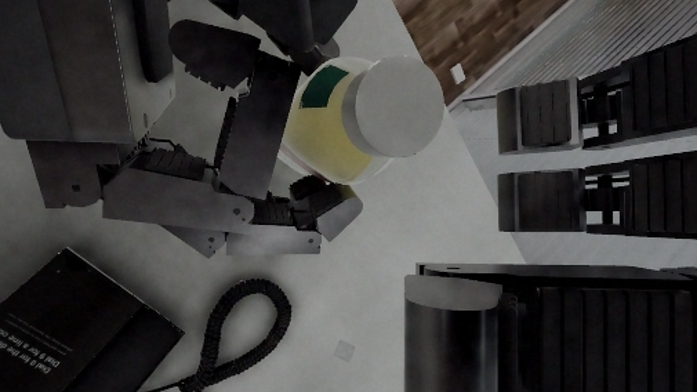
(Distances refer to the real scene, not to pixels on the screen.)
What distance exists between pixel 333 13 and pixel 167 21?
0.316 feet

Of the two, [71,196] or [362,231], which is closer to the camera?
[71,196]

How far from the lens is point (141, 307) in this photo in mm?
262

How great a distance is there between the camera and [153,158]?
0.379ft

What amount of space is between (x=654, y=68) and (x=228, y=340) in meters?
0.351

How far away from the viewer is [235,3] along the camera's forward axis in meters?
0.195

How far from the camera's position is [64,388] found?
216 millimetres

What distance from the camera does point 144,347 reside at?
0.259 meters

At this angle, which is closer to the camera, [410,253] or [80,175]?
[80,175]

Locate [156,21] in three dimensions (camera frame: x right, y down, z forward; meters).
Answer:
(-0.072, -0.064, 0.120)

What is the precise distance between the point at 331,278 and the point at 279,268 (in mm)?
60

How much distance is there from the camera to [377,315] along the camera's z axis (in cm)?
38.4

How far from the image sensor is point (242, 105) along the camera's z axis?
111mm

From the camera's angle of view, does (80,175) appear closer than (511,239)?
Yes

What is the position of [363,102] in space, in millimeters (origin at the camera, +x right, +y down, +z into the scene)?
(4, -31, 115)

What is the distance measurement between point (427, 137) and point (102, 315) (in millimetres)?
274

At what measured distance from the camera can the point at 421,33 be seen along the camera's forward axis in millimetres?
1193

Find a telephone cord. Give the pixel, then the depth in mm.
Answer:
(275,293), 314 mm
